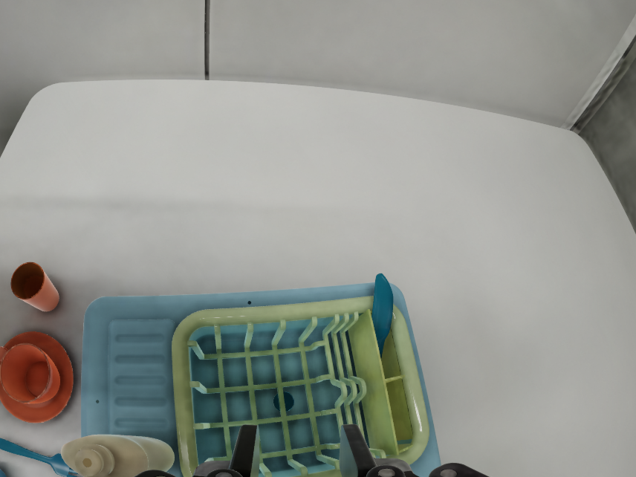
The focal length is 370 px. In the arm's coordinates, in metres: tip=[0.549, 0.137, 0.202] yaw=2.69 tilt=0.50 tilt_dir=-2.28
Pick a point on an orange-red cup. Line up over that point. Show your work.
Orange-red cup: pixel (18, 391)
Spot straight below the gripper: (262, 435)
Error right in the picture ≈ -0.241 m
Error up in the picture ≈ 0.005 m
Picture right, in the arm's axes = (cos(yaw), sin(yaw)) = (cos(2.69), sin(2.69)) = (-0.900, 0.436)
Picture up, in the arm's axes = (-sin(yaw), cos(yaw)) = (-0.436, -0.900)
Move = error right · picture right + error up · picture up = -0.241 · (-0.900, 0.436) + 0.005 · (-0.436, -0.900) = (0.215, -0.110) m
Target = tip + move = (0.549, 0.137) + (0.215, -0.110) = (0.764, 0.027) m
Length of the move = √(0.215² + (-0.110)²) = 0.242 m
Lined up before moving (within 0.02 m)? 0.242 ≥ 0.02, so no
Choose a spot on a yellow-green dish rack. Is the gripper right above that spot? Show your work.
Yellow-green dish rack: pixel (382, 383)
Spot straight below the gripper: (262, 435)
Error right in the picture ≈ 0.085 m
Error up in the picture ≈ 0.039 m
Picture right, in the arm's axes = (cos(yaw), sin(yaw)) = (cos(2.69), sin(2.69)) = (-0.900, 0.436)
Picture up, in the arm's axes = (-sin(yaw), cos(yaw)) = (-0.436, -0.900)
Move = error right · picture right + error up · picture up = 0.085 · (-0.900, 0.436) + 0.039 · (-0.436, -0.900) = (-0.094, 0.002) m
Target = tip + move = (0.549, 0.137) + (-0.094, 0.002) = (0.455, 0.139) m
Length of the move = √((-0.094)² + 0.002²) = 0.094 m
Lined up (within 0.02 m)? 0.094 ≥ 0.02, so no
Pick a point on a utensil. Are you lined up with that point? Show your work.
Utensil: pixel (386, 298)
Spot straight below the gripper: (262, 435)
Error right in the picture ≈ 0.088 m
Error up in the picture ≈ 0.103 m
Picture right, in the arm's axes = (cos(yaw), sin(yaw)) = (cos(2.69), sin(2.69)) = (-0.900, 0.436)
Picture up, in the arm's axes = (-sin(yaw), cos(yaw)) = (-0.436, -0.900)
Move = error right · picture right + error up · picture up = 0.088 · (-0.900, 0.436) + 0.103 · (-0.436, -0.900) = (-0.124, -0.054) m
Target = tip + move = (0.549, 0.137) + (-0.124, -0.054) = (0.425, 0.083) m
Length of the move = √((-0.124)² + (-0.054)²) = 0.135 m
Lined up (within 0.02 m)? 0.135 ≥ 0.02, so no
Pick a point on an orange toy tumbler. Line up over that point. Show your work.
Orange toy tumbler: pixel (42, 297)
Spot straight below the gripper: (262, 435)
Error right in the picture ≈ -0.225 m
Error up in the picture ≈ 0.104 m
Picture right, in the arm's axes = (cos(yaw), sin(yaw)) = (cos(2.69), sin(2.69)) = (-0.900, 0.436)
Picture up, in the arm's axes = (-sin(yaw), cos(yaw)) = (-0.436, -0.900)
Move = error right · picture right + error up · picture up = -0.225 · (-0.900, 0.436) + 0.104 · (-0.436, -0.900) = (0.157, -0.192) m
Target = tip + move = (0.549, 0.137) + (0.157, -0.192) = (0.706, -0.055) m
Length of the move = √(0.157² + (-0.192)²) = 0.248 m
Lined up before moving (within 0.02 m)? 0.248 ≥ 0.02, so no
